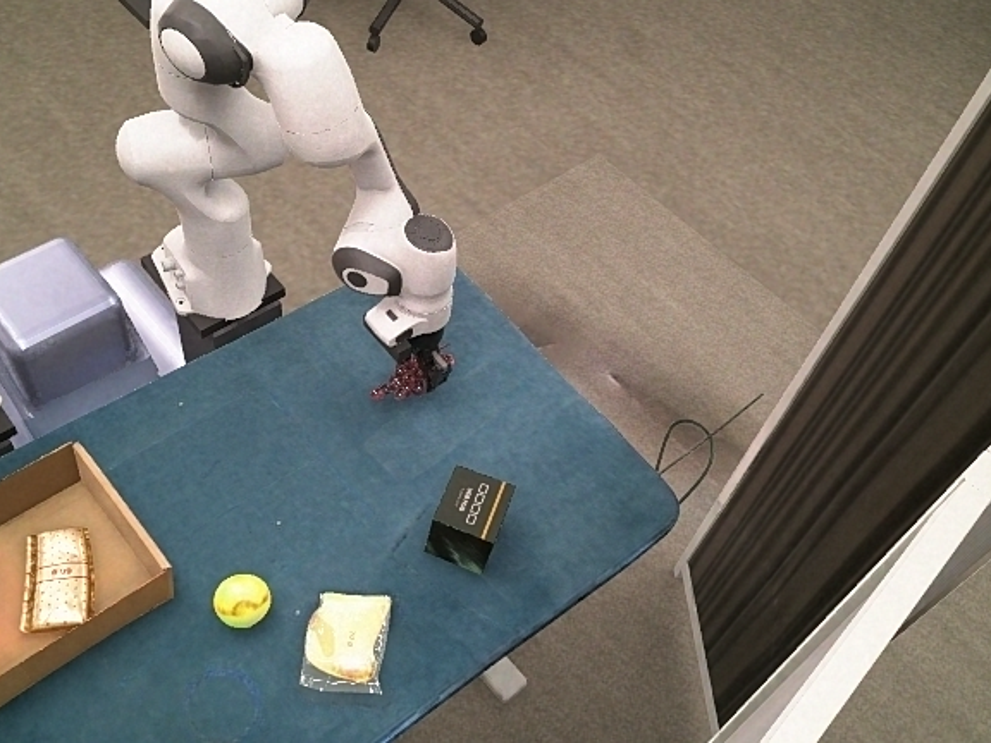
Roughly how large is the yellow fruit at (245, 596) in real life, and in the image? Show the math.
True span ~ 7.4 cm
Endpoints: (222, 620), (261, 581)
Apparent span = sqrt((261 - 222)**2 + (620 - 581)**2) = 55 px
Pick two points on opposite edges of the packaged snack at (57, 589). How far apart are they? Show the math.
True span ~ 15.1 cm
Endpoints: (57, 529), (57, 631)
Apparent span = 631 - 529 = 102 px
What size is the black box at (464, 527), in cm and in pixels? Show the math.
True span ~ 14.7 cm
Endpoints: (451, 562), (485, 474)
Apparent span = sqrt((485 - 451)**2 + (562 - 474)**2) = 94 px
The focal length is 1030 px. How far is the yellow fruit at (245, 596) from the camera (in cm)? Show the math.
Depth = focal length * true span / apparent span = 1030 * 7.4 / 55 = 138.6 cm
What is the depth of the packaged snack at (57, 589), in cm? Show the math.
Depth = focal length * true span / apparent span = 1030 * 15.1 / 102 = 152.5 cm
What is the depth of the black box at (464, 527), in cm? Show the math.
Depth = focal length * true span / apparent span = 1030 * 14.7 / 94 = 161.1 cm
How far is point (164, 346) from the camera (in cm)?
218.8
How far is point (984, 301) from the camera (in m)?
1.25
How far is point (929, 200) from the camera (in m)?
1.39
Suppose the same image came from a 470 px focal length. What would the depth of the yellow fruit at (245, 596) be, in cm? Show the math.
Depth = focal length * true span / apparent span = 470 * 7.4 / 55 = 63.2 cm
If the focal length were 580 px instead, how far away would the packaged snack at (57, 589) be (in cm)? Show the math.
Depth = focal length * true span / apparent span = 580 * 15.1 / 102 = 85.9 cm
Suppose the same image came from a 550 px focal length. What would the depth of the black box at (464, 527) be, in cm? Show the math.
Depth = focal length * true span / apparent span = 550 * 14.7 / 94 = 86.0 cm
